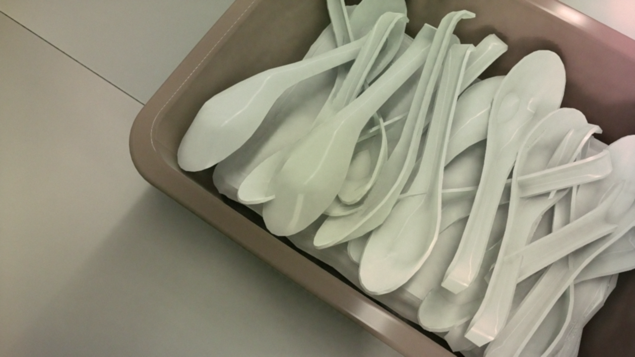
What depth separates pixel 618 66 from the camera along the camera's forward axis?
0.38 m

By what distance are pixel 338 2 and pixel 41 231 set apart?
246 millimetres

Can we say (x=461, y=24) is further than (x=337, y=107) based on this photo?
Yes

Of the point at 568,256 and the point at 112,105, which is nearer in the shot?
the point at 568,256

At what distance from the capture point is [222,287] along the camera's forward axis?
1.351 feet

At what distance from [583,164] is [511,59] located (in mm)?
91

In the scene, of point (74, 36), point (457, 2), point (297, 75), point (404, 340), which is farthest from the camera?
point (74, 36)

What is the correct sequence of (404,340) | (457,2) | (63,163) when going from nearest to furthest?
1. (404,340)
2. (457,2)
3. (63,163)

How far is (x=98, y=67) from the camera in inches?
18.61

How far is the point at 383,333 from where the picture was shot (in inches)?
12.19

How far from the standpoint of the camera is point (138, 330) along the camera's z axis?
15.77 inches

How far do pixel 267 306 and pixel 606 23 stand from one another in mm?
332

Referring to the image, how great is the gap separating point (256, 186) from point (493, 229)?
143 millimetres

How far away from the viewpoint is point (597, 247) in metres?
0.36

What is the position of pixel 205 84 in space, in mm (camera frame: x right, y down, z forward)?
(-65, -54, 374)

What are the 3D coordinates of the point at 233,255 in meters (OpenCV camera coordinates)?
(-0.054, 0.050, 0.420)

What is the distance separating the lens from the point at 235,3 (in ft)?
1.25

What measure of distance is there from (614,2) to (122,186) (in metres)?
0.39

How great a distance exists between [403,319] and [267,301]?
0.09 metres

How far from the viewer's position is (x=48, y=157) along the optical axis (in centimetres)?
44.5

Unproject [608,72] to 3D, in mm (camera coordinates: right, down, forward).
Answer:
(174, -63, 387)

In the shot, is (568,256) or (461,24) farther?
(461,24)

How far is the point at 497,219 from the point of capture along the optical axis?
0.39 meters
